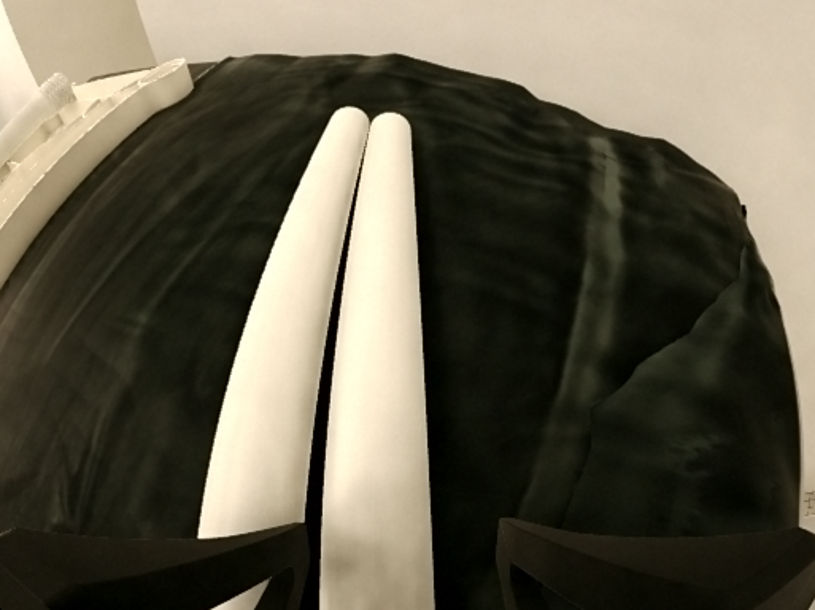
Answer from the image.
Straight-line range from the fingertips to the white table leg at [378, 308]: 77 millimeters.
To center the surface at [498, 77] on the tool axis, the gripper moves 79 millimeters to the right and 281 millimeters up.
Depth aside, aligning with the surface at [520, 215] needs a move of 64 millimeters to the right and 124 millimeters up.
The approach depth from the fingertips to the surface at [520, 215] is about 101 millimeters.
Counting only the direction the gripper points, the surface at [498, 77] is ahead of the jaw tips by 166 millimeters.
